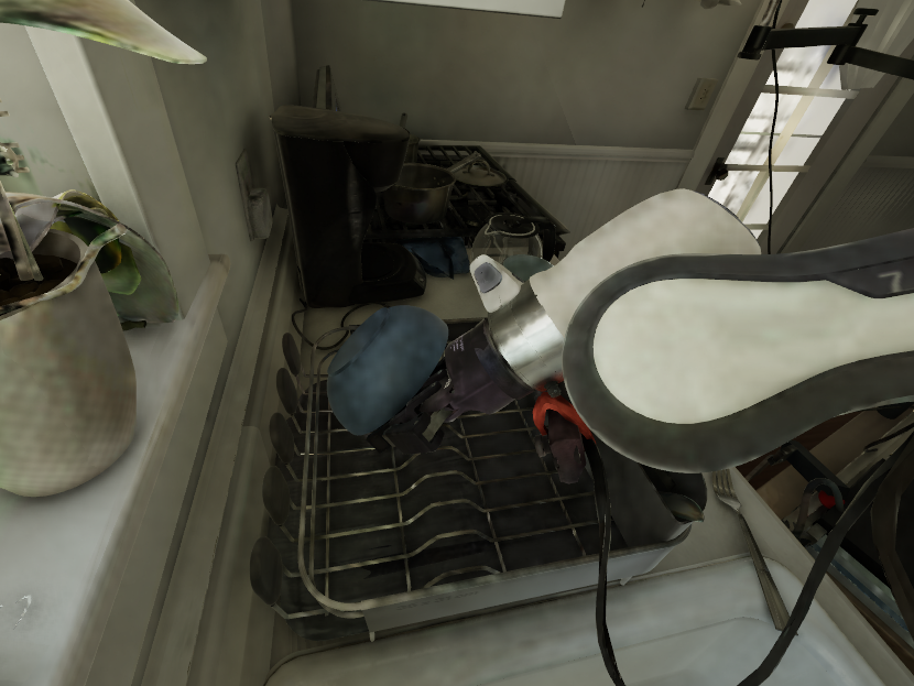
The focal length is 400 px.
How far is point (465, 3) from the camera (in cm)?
31.7
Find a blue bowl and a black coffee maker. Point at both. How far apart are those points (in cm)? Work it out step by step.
Blue bowl: at (404, 354), depth ≈ 39.8 cm
Black coffee maker: at (358, 160), depth ≈ 61.2 cm
Offset in the image plane ≈ 28.9 cm
Depth offset = 61.2 - 39.8 = 21.4 cm
Total distance = sqrt(offset in the image plane^2 + depth offset^2) = sqrt(28.9^2 + 21.4^2) = 36.0 cm
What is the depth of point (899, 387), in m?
0.135
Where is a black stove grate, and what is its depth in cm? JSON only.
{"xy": [446, 231], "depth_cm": 95.9}
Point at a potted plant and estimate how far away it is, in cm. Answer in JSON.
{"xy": [72, 385], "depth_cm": 16.5}
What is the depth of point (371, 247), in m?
0.861
